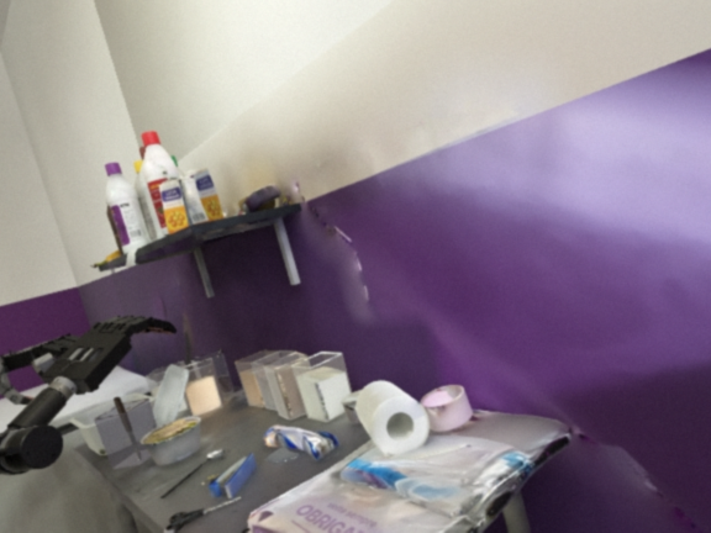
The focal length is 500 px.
The distance from the camera to the white paper roll located at (391, 437) is 32.5 inches.
Along the camera's viewing axis, the spot at (226, 443) is 47.2 inches out.
The range from the camera to the black handled scissors located at (188, 518) is 34.4 inches.
The spot at (161, 400) appears at a camera distance of 59.6 inches.
Of the spot at (351, 410) and the spot at (417, 526), the shallower in depth is the spot at (417, 526).
Between the spot at (170, 494) and the spot at (149, 322), the one lying at greater depth is the spot at (149, 322).
